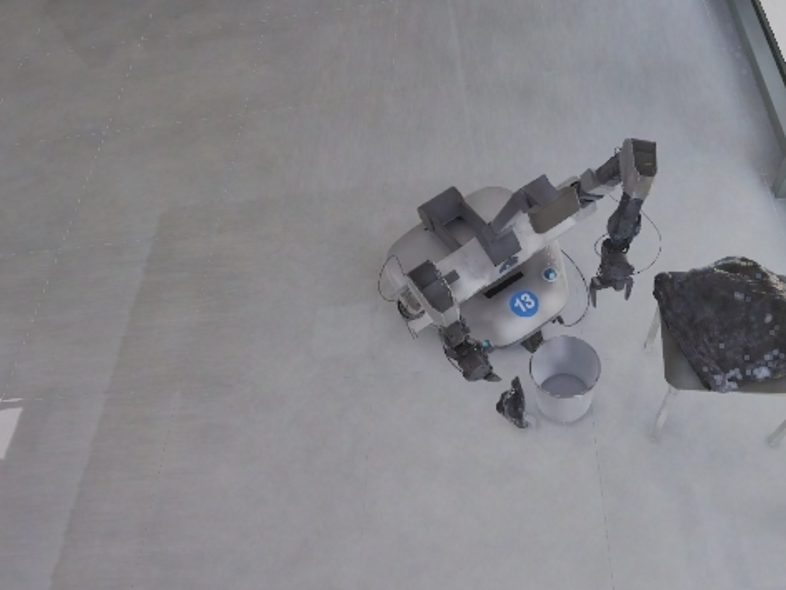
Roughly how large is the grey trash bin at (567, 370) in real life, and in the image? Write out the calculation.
Physical span ≈ 29.9 cm
Edge pixels: (565, 335), (565, 421)
Apparent span = 421 - 335 = 86 px
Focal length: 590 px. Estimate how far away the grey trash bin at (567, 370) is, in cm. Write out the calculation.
Distance = focal length · physical span / apparent span = 590 · 29.9 / 86 = 205.1 cm
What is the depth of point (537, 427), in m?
2.056
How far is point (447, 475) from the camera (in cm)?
202.3
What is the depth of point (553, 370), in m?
2.108
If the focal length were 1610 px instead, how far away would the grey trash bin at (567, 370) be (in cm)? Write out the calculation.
Distance = focal length · physical span / apparent span = 1610 · 29.9 / 86 = 559.8 cm
